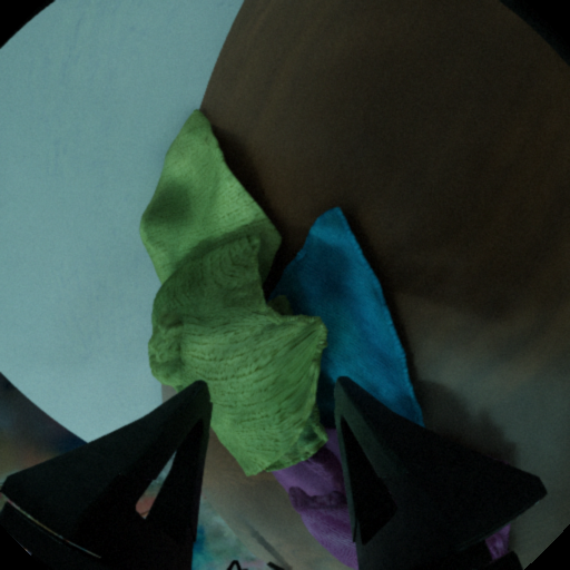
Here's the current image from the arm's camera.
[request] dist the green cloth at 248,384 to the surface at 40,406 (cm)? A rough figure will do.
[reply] 68
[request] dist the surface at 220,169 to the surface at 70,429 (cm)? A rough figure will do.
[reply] 94
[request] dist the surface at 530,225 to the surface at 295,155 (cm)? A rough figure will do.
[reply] 13
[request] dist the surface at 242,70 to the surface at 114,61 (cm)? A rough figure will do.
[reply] 13
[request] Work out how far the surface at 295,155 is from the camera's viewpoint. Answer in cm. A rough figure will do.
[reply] 15
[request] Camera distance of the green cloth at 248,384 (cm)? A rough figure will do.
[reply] 14
